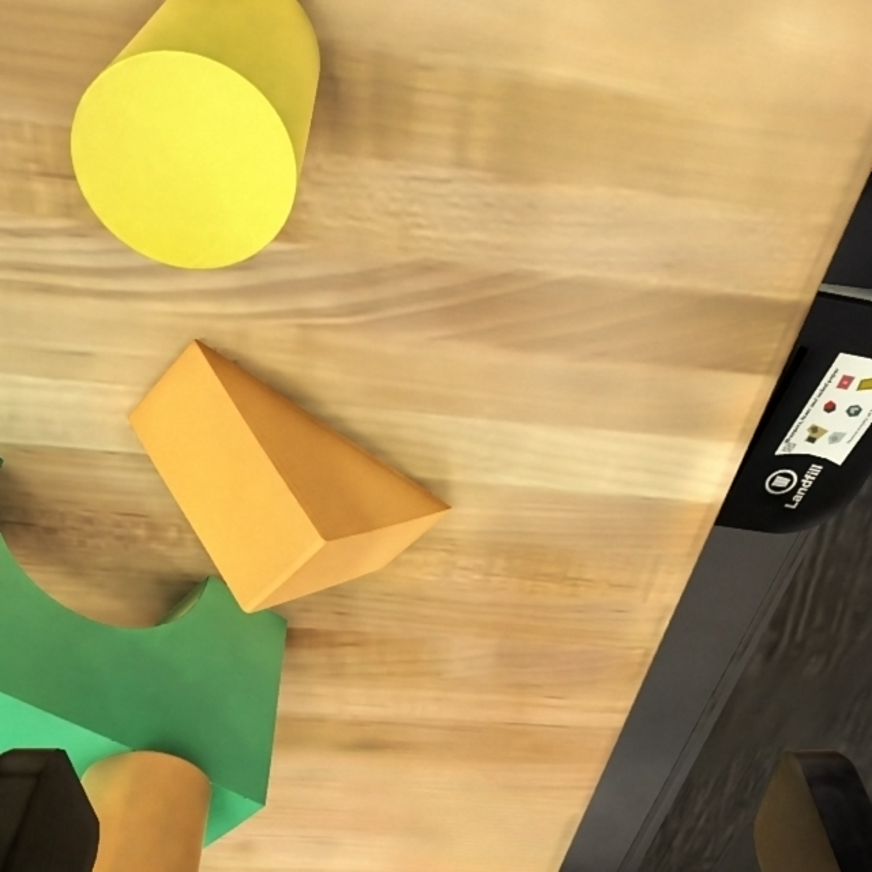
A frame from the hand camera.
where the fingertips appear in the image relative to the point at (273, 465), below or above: below
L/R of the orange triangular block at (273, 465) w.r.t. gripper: left
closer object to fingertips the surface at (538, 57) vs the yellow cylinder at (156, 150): the yellow cylinder at (156, 150)
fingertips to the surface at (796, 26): 18.6 cm
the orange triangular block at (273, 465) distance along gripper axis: 11.5 cm
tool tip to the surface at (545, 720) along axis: 15.2 cm
